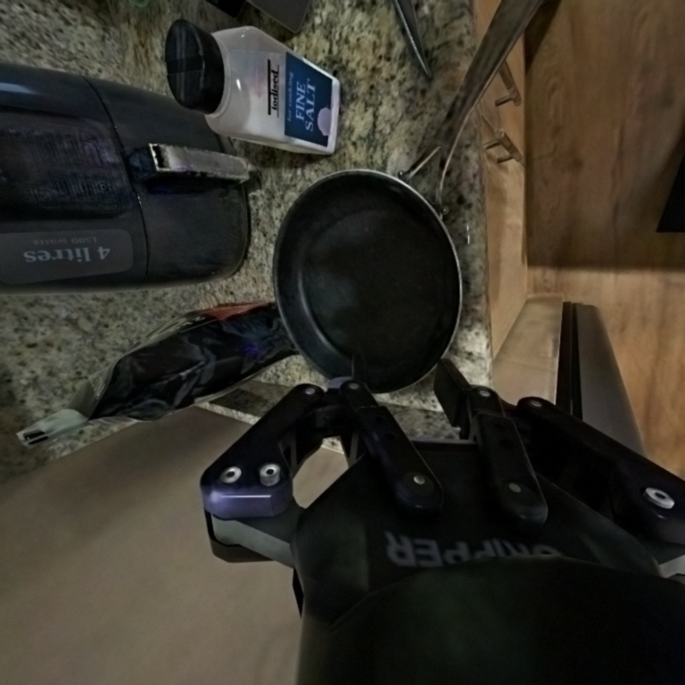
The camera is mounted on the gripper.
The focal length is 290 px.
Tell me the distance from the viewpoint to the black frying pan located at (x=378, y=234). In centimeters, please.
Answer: About 35.7 cm from the camera.
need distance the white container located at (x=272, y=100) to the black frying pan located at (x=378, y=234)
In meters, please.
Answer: About 0.168 m, straight-line.
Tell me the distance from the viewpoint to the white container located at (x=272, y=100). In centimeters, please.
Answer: It's 26.7 cm away.
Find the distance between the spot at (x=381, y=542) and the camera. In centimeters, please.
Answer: That's 6.3 cm.
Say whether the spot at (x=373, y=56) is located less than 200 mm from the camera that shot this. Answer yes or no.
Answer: No.
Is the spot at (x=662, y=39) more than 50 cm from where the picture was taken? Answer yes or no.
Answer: Yes.
